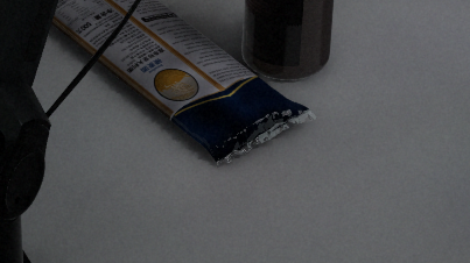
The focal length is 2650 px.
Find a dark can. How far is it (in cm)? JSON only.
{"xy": [275, 44], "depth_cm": 216.0}
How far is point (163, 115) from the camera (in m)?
2.137
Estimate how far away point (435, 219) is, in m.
2.058
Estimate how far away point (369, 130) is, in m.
2.140
